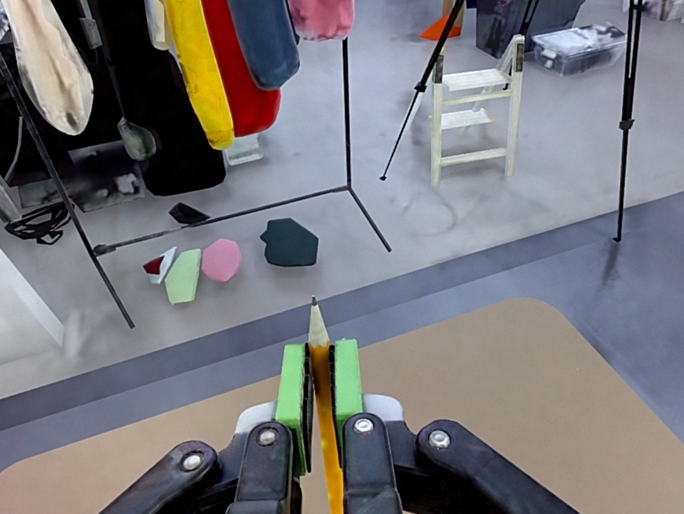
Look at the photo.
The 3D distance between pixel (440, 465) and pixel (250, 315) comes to 161 cm.
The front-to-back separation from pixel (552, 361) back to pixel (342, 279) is 132 cm.
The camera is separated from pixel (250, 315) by 166 cm.
